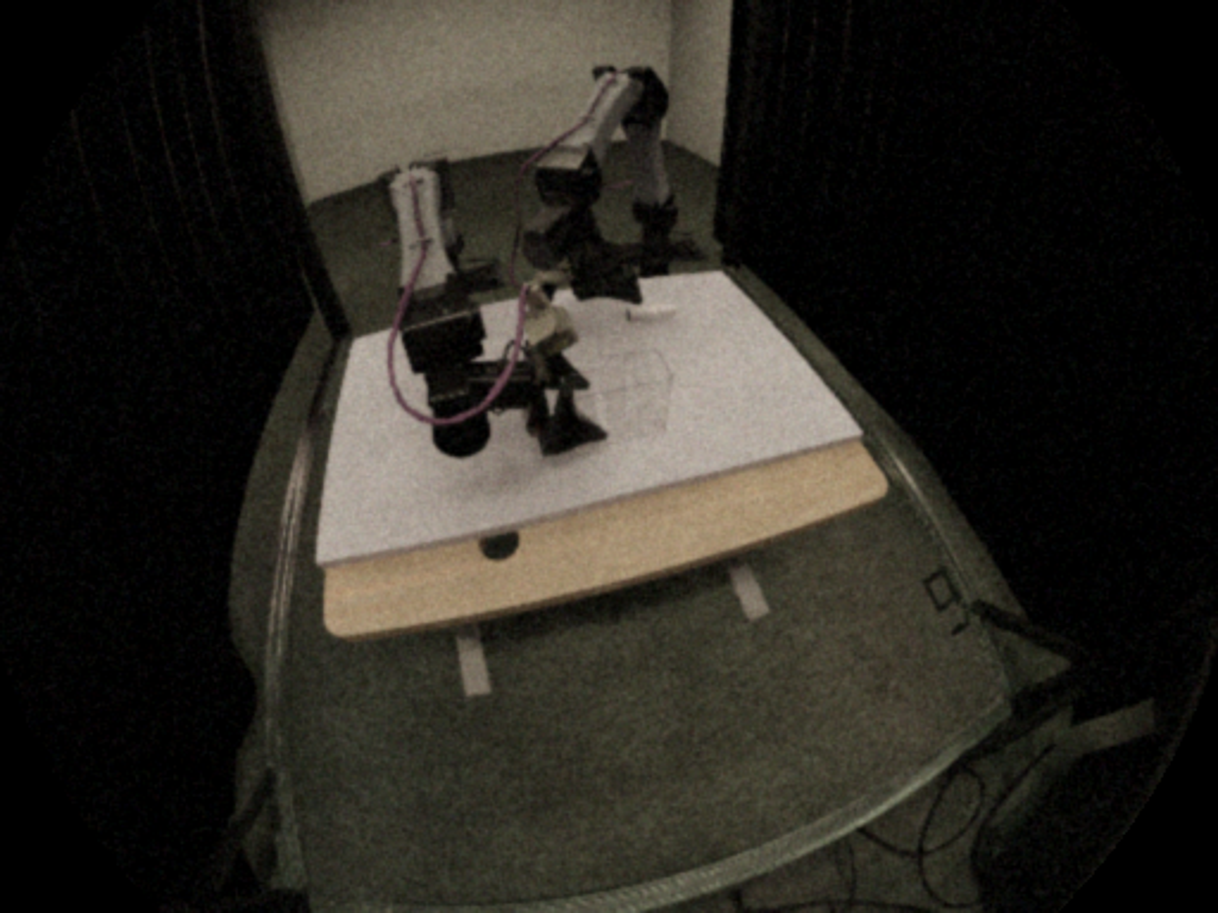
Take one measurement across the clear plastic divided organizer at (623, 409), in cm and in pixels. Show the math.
True size ≈ 11.0 cm
Opposite edges: (611, 356), (631, 439)
Apparent size = √((631 − 611)² + (439 − 356)²) = 85 px
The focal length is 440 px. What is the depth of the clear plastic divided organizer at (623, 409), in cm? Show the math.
Depth = focal length × true size ÷ apparent size = 440 × 11.0 ÷ 85 = 56.9 cm
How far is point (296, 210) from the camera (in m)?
1.255
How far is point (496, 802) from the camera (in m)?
0.752
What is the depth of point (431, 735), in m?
0.842
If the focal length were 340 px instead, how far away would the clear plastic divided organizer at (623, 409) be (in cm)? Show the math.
Depth = focal length × true size ÷ apparent size = 340 × 11.0 ÷ 85 = 44.0 cm
